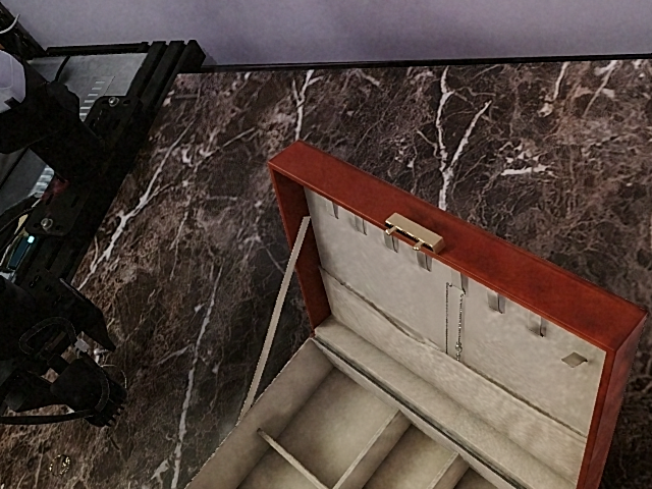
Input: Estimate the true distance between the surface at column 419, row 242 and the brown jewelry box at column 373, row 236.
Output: about 78mm
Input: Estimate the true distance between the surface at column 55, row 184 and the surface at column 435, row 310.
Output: about 551mm
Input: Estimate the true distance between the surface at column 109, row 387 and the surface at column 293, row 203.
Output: about 218mm
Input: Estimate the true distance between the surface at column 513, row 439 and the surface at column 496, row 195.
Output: about 247mm
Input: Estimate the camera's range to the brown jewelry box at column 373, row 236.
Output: about 429mm
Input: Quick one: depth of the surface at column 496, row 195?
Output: about 622mm
